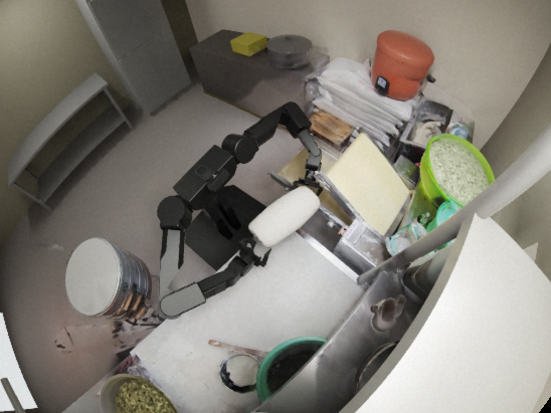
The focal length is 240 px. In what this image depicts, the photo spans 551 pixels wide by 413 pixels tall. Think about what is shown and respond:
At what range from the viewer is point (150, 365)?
86.8 cm

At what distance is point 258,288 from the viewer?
3.350ft

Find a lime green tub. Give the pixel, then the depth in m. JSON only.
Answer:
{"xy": [429, 185], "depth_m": 0.906}

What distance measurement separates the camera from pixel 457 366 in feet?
0.680

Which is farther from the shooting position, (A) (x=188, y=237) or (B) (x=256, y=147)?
(A) (x=188, y=237)

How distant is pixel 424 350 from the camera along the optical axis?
0.227 meters

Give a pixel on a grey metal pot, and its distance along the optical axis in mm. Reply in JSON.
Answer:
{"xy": [280, 51], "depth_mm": 1710}

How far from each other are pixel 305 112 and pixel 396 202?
1.485m

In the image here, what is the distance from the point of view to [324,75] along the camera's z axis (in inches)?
66.33

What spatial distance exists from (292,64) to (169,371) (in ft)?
7.520

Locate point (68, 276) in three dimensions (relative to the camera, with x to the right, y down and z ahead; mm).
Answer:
(-1339, 479, 1115)

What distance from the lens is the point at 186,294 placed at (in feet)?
2.549

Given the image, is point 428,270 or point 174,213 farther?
point 174,213

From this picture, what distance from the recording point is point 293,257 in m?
1.073

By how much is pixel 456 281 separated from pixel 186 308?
0.797m

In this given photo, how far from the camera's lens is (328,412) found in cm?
53.1

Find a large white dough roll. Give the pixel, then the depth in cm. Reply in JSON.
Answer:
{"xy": [295, 213], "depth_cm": 103.5}

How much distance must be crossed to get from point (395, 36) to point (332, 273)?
1.530m

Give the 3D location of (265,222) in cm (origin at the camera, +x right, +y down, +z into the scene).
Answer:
(-4.1, 6.9, 102.4)

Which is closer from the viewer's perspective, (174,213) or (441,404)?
(441,404)
